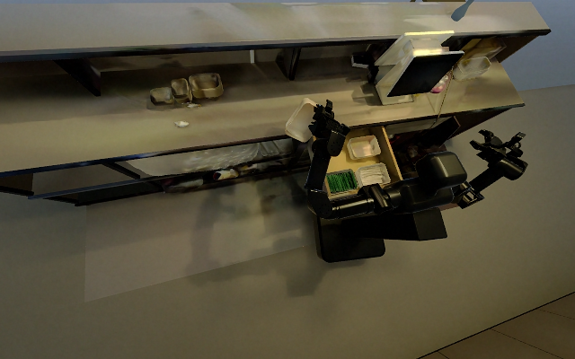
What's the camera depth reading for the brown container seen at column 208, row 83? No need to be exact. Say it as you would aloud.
one hundred eighteen centimetres

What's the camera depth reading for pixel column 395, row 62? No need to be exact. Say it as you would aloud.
one hundred thirty-six centimetres

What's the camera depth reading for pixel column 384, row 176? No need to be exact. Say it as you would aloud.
one hundred forty-three centimetres

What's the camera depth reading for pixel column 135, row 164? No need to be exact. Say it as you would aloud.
one hundred sixteen centimetres

